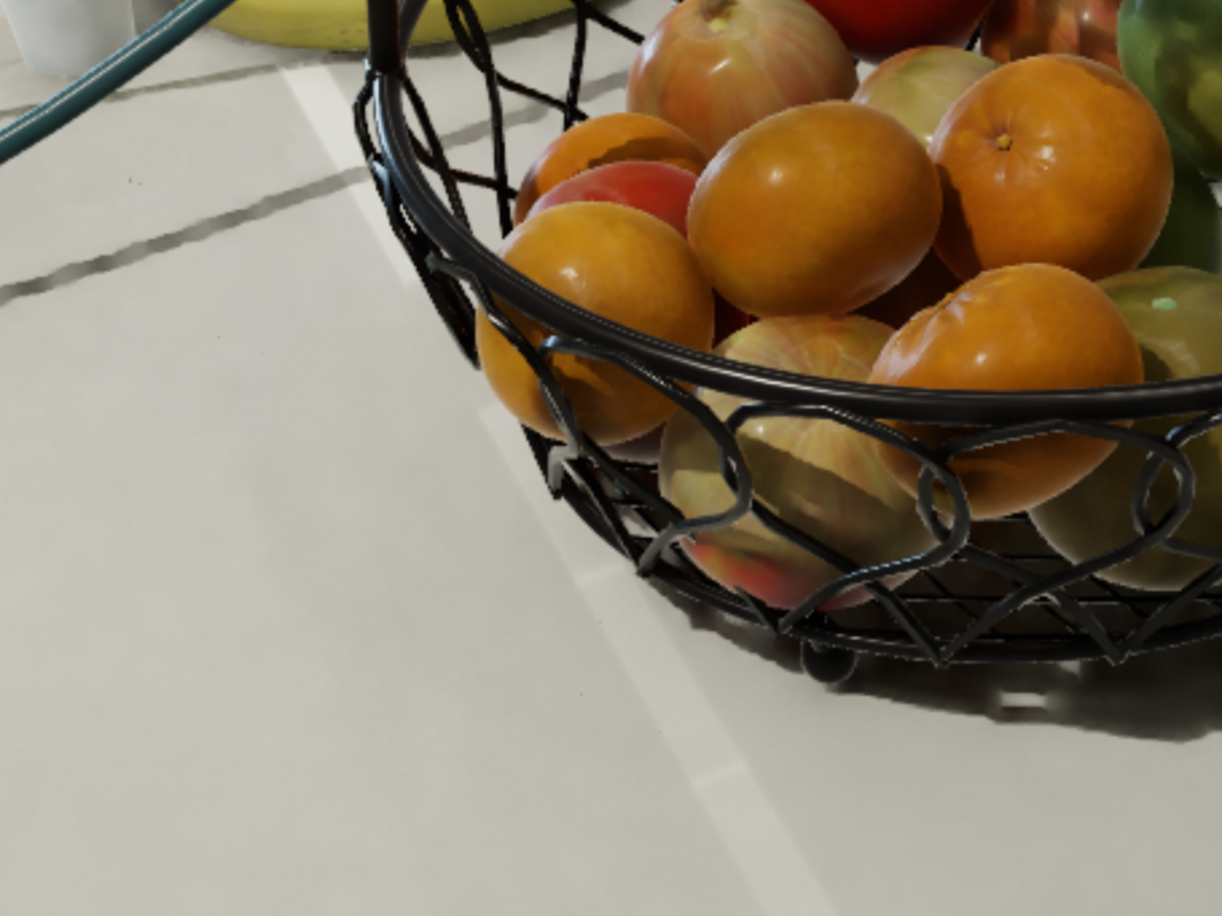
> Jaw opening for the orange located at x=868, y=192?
5.3 centimetres
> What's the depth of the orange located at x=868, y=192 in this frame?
50.1 centimetres
